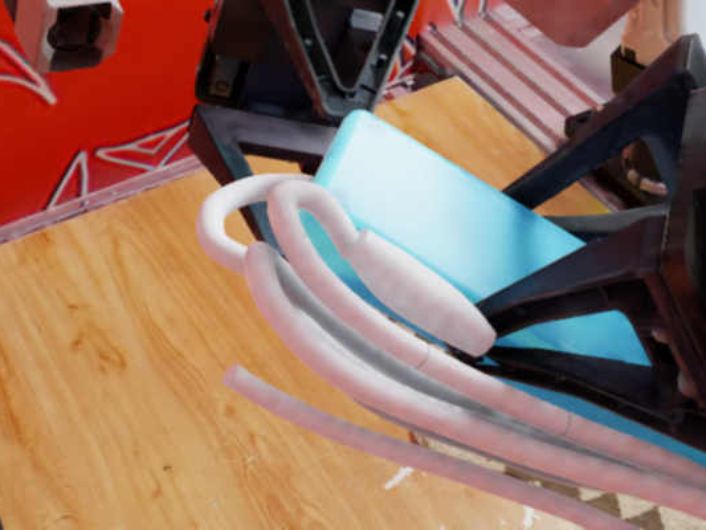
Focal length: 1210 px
- Let me know the depth of point <296, 160>.
A) 27.1 cm
B) 48.3 cm
- B
- Next: depth of point <661, 195> minus depth of point <689, 285>.
A) 48.2 cm
B) 72.7 cm
C) 31.9 cm
D) 21.2 cm
- B
- Distance between point <454, 355> and point <229, 90> please
A) 33.0 cm
B) 54.7 cm
C) 90.7 cm
D) 19.9 cm
- D
- How far from the camera would you say point <229, 90> is?
A) 160.3 cm
B) 89.1 cm
C) 27.5 cm
D) 49.5 cm
- D
